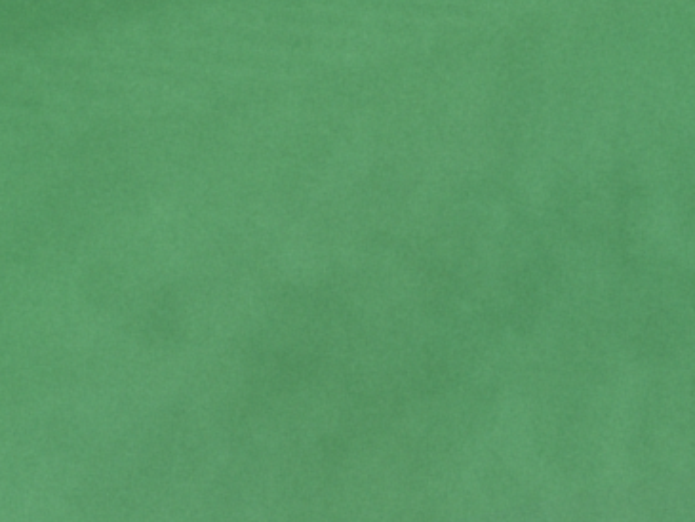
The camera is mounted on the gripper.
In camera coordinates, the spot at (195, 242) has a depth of 111.8 centimeters.
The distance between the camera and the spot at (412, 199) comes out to 110.9 centimeters.
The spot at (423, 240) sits 109.3 centimeters from the camera.
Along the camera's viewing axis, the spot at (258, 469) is 103.5 centimeters out.
